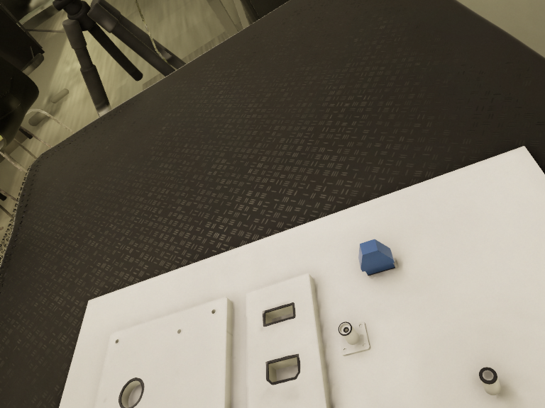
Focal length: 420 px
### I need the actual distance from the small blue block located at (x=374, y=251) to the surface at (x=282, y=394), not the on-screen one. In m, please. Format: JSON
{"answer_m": 0.100}

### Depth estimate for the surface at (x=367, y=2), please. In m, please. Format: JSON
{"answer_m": 0.510}

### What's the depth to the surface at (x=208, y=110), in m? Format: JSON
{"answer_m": 0.528}

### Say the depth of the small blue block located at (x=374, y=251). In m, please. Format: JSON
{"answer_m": 0.256}

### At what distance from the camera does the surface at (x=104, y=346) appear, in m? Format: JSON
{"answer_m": 0.350}

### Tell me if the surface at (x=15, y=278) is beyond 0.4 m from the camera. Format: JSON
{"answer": true}

